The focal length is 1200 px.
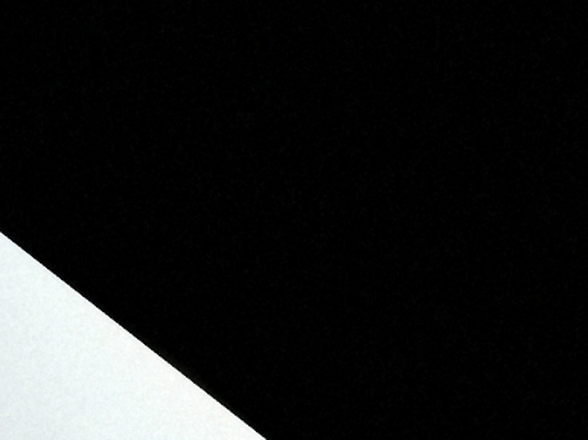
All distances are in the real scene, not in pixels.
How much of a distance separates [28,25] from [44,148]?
0.264 m

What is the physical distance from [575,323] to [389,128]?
131mm

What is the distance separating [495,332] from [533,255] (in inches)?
4.49

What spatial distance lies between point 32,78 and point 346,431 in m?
0.423

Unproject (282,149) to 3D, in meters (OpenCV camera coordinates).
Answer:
(-0.006, -0.040, 0.686)

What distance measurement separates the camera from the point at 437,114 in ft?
1.717

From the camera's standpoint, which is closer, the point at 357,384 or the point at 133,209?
the point at 357,384

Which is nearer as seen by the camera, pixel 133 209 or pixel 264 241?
pixel 264 241

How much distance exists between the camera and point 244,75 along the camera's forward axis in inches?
25.38

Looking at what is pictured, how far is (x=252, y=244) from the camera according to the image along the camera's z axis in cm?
86.8

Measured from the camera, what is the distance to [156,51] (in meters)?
0.713

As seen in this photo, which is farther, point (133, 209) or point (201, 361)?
point (201, 361)

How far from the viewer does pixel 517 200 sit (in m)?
0.529

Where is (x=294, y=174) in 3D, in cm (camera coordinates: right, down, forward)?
(0.0, -2.6, 70.1)

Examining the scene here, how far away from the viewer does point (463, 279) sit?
63.8 cm

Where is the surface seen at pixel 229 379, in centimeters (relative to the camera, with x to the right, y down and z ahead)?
(-7.1, 17.5, 131.5)

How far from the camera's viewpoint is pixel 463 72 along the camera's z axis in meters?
0.482

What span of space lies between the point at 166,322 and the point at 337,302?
0.525 m

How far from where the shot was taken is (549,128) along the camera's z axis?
0.467 metres

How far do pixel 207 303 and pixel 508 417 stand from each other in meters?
0.420

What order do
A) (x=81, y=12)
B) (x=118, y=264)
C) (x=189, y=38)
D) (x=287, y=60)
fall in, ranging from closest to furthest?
1. (x=287, y=60)
2. (x=189, y=38)
3. (x=81, y=12)
4. (x=118, y=264)

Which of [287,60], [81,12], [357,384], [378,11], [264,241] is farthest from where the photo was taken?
[357,384]

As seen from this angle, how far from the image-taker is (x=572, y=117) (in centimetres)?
45.0
